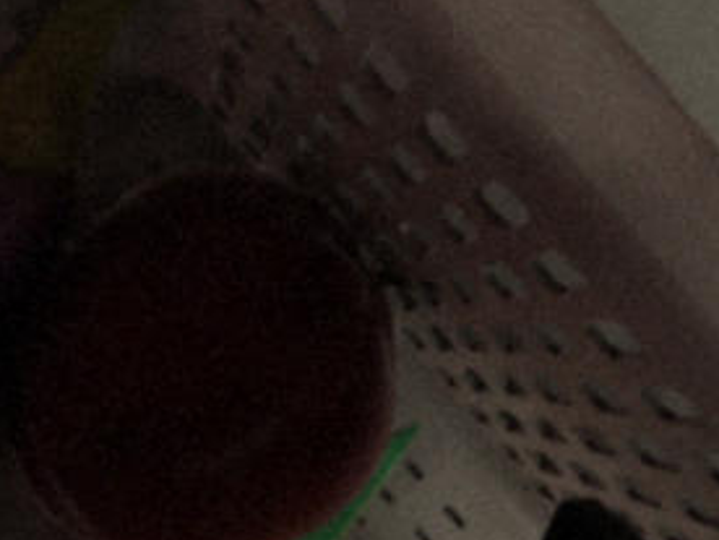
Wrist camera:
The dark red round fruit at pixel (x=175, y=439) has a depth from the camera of 11.2 cm.
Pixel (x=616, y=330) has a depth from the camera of 19.3 cm.
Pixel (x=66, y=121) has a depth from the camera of 11.9 cm.
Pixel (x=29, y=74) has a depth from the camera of 11.5 cm.
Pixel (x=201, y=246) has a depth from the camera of 11.8 cm.
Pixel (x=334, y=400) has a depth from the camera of 12.2 cm.
